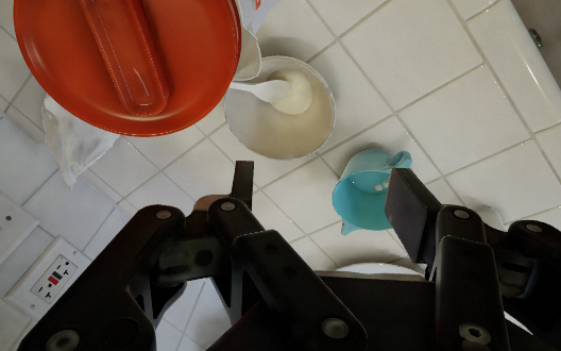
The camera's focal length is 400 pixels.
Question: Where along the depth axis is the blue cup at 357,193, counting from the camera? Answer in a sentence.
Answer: The distance between the lens and the blue cup at 357,193 is 54.9 centimeters.

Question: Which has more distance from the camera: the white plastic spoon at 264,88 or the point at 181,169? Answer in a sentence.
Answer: Ranking the point at 181,169 and the white plastic spoon at 264,88 by depth, the farther comes out as the point at 181,169.

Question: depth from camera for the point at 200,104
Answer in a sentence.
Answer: The point at 200,104 is at a depth of 24.7 centimeters.

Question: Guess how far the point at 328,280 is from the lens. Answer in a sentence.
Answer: Along the camera's viewing axis, the point at 328,280 is 9.7 centimeters out.

